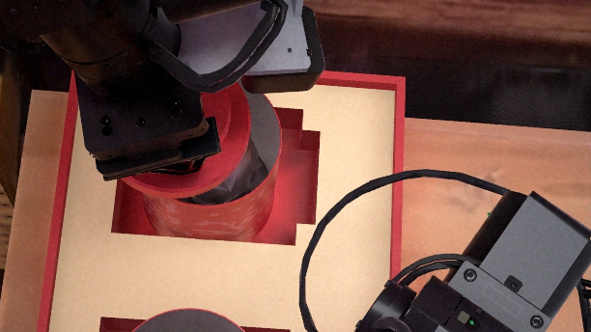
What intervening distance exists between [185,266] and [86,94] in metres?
0.211

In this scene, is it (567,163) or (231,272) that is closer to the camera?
(231,272)

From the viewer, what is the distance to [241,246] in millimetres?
828

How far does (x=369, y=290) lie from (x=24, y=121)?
450 mm

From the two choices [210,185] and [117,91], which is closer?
[117,91]

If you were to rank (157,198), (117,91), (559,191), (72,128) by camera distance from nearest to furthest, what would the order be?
(117,91)
(157,198)
(72,128)
(559,191)

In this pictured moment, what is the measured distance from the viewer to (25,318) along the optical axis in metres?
0.847

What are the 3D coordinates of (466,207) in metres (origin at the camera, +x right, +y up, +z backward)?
(0.128, -0.031, -0.898)

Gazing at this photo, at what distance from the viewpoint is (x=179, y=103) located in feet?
2.069

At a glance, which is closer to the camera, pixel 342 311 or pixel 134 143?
pixel 134 143

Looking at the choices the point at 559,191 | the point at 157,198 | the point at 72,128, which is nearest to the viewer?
the point at 157,198

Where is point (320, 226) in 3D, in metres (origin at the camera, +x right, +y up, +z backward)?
(0.013, -0.032, -0.648)

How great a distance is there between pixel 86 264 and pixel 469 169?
11.63 inches

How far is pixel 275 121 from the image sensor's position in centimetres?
79.3

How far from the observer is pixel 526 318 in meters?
0.571

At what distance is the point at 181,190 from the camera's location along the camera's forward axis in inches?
28.54

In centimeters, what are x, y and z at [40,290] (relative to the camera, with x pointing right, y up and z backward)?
(-18.1, -8.8, -85.5)

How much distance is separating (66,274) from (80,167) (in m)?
0.077

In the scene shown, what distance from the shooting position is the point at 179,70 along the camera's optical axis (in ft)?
1.910

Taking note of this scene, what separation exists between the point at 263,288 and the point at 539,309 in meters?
0.283

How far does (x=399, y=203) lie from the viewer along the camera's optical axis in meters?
0.834

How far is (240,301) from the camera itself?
81.5 centimetres

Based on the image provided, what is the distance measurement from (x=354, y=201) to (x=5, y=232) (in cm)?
46.6
